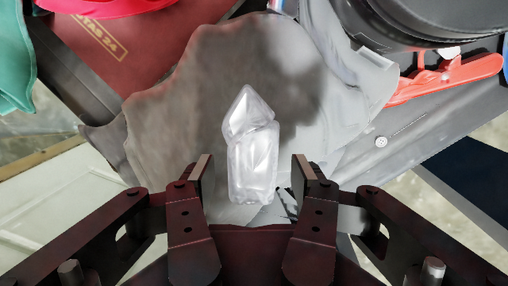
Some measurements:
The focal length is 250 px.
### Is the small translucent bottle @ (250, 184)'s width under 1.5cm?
No

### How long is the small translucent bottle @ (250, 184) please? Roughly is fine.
8cm

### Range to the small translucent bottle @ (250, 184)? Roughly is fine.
18cm

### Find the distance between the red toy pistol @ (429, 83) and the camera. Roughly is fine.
21cm

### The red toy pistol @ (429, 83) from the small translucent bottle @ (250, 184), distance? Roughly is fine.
18cm

